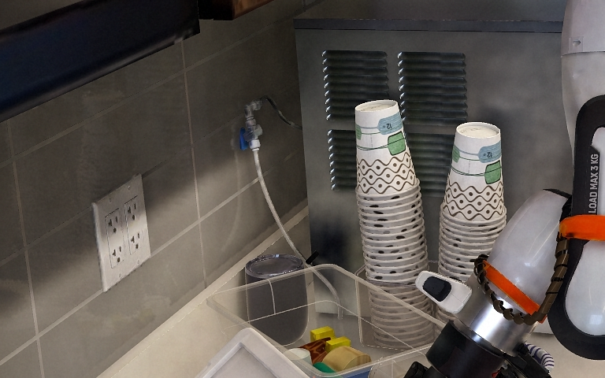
**Question:** Depth check: which is nearer the camera, pixel <216, 361> or pixel <565, 283>?
1) pixel <216, 361>
2) pixel <565, 283>
**Answer:** 2

**Question:** Pick the nearer of pixel <488, 250> and pixel <33, 128>.
1) pixel <488, 250>
2) pixel <33, 128>
**Answer:** 2

**Question:** How far apart are pixel <2, 327> and pixel <598, 298> in real space, point to point?
1) 0.3 m
2) 0.6 m
**Answer:** 2

**Question:** Where along the depth axis is pixel <598, 298>, counting from the camera?
1) 0.9 m
2) 0.6 m
3) 1.5 m
4) 2.4 m
**Answer:** 3

**Question:** What distance is pixel <2, 327> from the camera at?
1) 5.2 m
2) 0.9 m
3) 2.9 m
4) 1.7 m
**Answer:** 4

**Question:** Estimate depth: pixel <65, 363>.
1) 3.9 m
2) 1.8 m
**Answer:** 2

